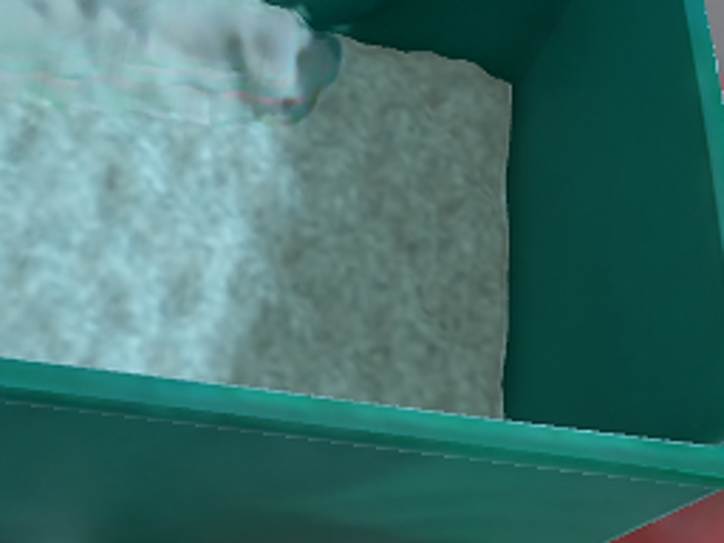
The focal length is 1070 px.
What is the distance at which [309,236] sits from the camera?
582 millimetres

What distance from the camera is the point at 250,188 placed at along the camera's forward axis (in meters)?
0.582

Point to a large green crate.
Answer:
(598, 425)

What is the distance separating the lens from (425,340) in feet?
1.891

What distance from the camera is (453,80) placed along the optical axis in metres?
0.655

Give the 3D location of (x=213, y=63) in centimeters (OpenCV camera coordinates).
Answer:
(-8.4, -11.6, 60.2)

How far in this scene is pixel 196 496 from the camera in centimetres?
42.0

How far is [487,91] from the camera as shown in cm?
66.2

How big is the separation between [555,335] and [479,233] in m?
0.097

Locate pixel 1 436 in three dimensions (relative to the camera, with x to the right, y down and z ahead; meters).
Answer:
(-0.128, 0.059, 0.368)

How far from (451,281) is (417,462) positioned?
0.242 metres

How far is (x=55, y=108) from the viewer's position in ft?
1.840

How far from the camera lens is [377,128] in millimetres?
627
